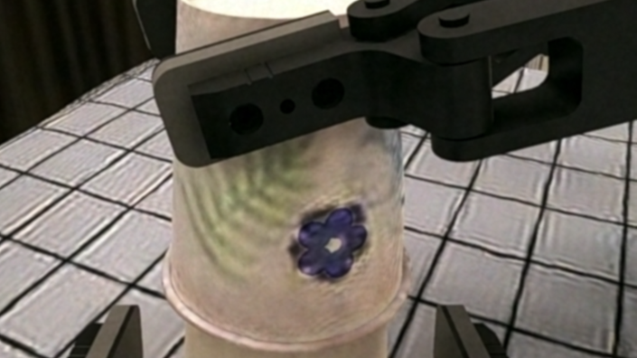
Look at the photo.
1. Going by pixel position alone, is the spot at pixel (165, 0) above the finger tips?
yes
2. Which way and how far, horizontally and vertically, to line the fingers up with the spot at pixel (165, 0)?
left: 33 mm; up: 94 mm
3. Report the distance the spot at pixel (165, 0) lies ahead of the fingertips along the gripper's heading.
7 mm
